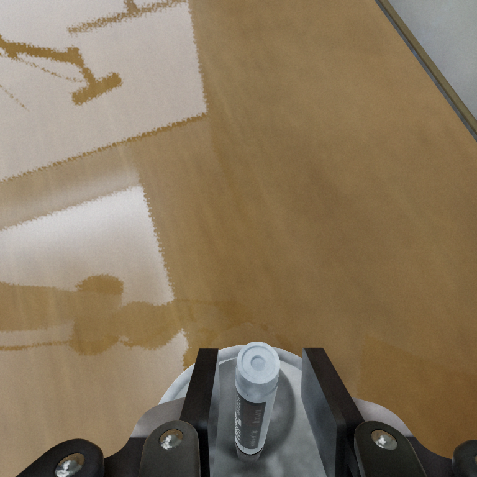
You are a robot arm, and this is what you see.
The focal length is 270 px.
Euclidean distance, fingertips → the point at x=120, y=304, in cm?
15.2

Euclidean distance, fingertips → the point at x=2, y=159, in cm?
30.1

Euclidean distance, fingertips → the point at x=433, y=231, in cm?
21.0

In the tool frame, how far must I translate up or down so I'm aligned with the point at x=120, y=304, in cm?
1.5 down

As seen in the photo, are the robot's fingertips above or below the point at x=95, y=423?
above

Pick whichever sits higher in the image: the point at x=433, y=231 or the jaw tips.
the point at x=433, y=231

